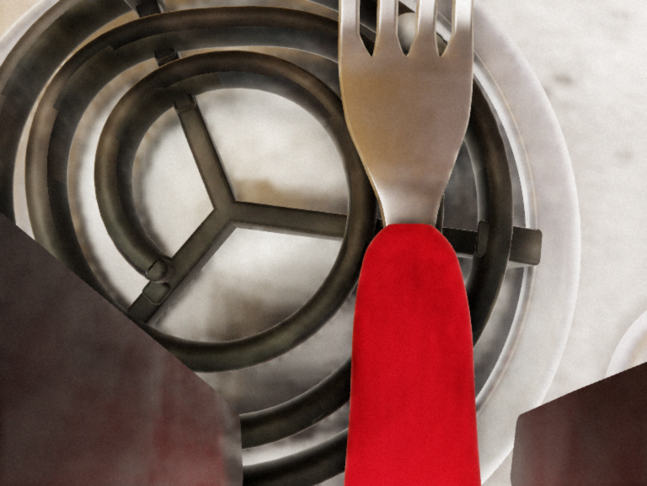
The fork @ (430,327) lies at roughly 2.9 inches from the camera.
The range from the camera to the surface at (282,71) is 3.6 inches.
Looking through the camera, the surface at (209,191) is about 3.7 inches away.
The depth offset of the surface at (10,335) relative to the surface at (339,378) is -2.4 inches.
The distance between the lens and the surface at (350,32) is 3.5 inches.
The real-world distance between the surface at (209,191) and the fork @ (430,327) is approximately 1.9 inches.
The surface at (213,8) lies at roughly 3.6 inches from the camera.
